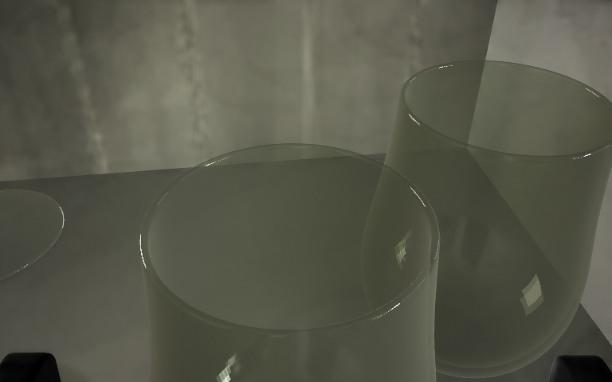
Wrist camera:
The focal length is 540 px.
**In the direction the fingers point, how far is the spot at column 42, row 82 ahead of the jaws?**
About 0.209 m, forward only.

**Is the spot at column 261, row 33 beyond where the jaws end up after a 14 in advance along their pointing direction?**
no

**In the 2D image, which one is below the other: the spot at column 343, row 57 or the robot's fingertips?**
In the 2D image, the robot's fingertips are below the spot at column 343, row 57.

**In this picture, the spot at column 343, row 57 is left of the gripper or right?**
Pretty sure it's right.

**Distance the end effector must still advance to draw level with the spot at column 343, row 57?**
Roughly 0.232 m.

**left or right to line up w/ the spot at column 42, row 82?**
From what I can see, left.

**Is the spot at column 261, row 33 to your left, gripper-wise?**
yes

